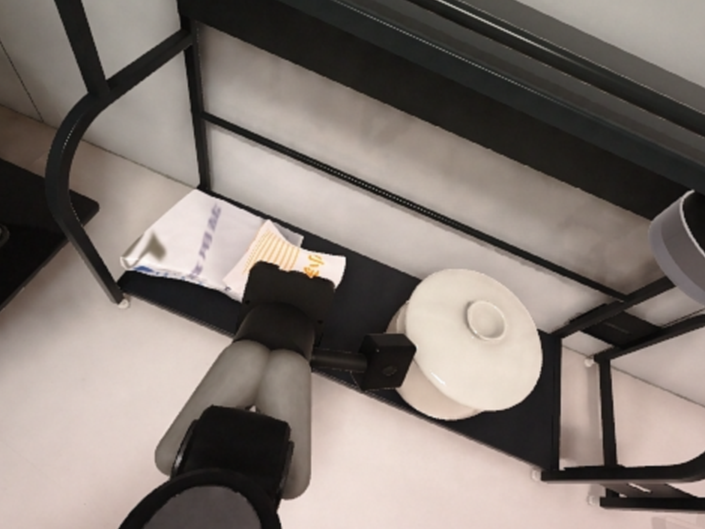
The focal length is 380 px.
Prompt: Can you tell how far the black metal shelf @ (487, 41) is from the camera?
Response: Maybe 184 millimeters.

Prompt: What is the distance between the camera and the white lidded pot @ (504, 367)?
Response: About 334 millimeters from the camera.

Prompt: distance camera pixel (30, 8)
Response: Depth: 376 millimeters.

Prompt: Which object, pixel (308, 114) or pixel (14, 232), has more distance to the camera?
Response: I think pixel (14, 232).

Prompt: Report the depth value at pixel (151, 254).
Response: Roughly 373 millimeters.

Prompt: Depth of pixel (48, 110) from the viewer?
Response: I'd say 493 millimeters.

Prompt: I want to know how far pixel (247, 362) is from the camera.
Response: The depth is 235 millimeters.

